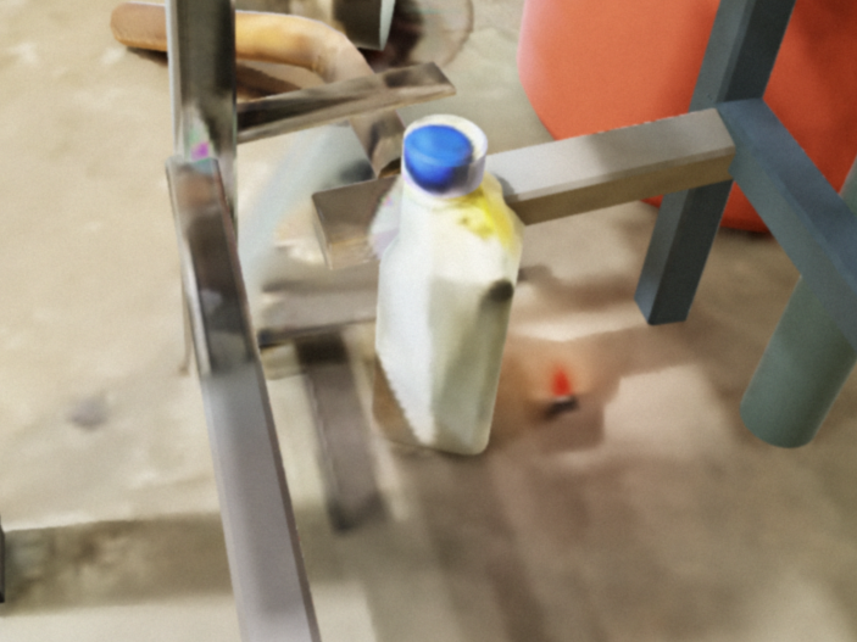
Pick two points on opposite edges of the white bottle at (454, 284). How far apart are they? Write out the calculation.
True size: about 6.5 cm
Endpoints: (379, 271), (514, 295)
Apparent size = sqrt((514 - 379)^2 + (295 - 271)^2) = 137 px
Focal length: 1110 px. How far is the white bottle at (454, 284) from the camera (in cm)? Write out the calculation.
Depth = focal length * true size / apparent size = 1110 * 6.5 / 137 = 52.7 cm
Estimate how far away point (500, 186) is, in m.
0.536
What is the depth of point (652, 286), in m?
0.678
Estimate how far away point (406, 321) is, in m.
0.536
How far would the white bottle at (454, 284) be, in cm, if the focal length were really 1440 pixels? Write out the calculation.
Depth = focal length * true size / apparent size = 1440 * 6.5 / 137 = 68.3 cm
